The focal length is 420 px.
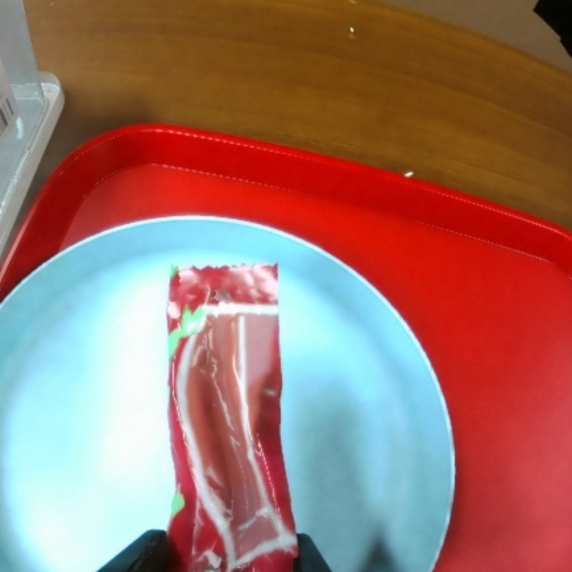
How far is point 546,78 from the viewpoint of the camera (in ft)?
0.92

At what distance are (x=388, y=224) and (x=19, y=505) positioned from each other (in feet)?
0.66

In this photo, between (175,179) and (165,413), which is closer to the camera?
(165,413)

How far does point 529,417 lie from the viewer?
0.534 ft

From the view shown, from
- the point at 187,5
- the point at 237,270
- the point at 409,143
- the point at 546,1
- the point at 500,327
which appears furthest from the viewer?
the point at 187,5

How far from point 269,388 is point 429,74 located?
0.846 feet

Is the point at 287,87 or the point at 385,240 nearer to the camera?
the point at 385,240

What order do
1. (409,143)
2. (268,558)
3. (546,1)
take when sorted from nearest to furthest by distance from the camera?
(546,1), (268,558), (409,143)

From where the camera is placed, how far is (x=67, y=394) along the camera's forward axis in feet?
0.47

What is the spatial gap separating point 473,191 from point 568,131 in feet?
0.45

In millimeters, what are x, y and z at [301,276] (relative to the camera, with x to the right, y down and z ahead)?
(6, -4, 168)

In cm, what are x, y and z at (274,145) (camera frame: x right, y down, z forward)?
(-0.5, -6.5, 18.6)

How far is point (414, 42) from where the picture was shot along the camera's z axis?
0.27m

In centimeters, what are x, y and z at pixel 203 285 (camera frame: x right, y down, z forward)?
(-2.0, 0.0, 10.1)

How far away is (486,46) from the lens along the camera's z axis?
285 mm

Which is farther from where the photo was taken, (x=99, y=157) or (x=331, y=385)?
(x=99, y=157)

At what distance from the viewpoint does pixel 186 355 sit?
96mm

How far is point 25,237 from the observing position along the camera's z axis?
0.15 meters

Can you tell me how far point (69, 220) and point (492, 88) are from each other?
0.960 feet

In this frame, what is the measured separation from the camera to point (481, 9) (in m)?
0.27

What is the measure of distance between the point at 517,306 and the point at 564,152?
149 mm

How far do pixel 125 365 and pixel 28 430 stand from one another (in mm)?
50

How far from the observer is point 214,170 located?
0.631 ft
